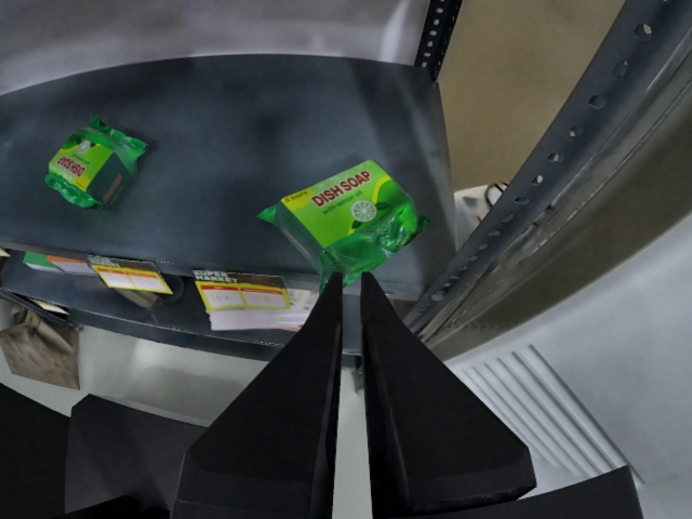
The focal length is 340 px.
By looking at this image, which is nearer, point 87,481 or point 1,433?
point 87,481

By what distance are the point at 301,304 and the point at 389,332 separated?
56.5cm

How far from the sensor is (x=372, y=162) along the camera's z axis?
0.316 metres

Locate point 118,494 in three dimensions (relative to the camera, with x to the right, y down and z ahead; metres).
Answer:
(-0.631, 0.651, 0.643)

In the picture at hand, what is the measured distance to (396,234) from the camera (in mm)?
310

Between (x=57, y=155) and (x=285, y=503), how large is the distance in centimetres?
47.3

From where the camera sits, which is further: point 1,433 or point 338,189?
point 1,433

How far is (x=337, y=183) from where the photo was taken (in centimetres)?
30.1

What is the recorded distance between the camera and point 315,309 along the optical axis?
3.25 inches

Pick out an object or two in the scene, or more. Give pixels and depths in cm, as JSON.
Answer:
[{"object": "price card", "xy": [274, 296], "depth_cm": 36.5}, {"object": "green packet", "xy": [380, 221], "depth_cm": 29.0}, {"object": "bag", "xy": [38, 351], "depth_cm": 85.9}]

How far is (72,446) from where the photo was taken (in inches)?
26.66

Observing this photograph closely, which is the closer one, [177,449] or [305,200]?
[305,200]

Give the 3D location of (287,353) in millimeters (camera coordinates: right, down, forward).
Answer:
(-12, 18, 65)

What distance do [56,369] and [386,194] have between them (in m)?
1.324

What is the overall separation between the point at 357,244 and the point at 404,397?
0.237 m

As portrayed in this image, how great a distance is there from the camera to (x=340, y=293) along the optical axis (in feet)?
0.299

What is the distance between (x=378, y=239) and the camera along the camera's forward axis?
29.8 centimetres

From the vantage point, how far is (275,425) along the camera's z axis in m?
0.047
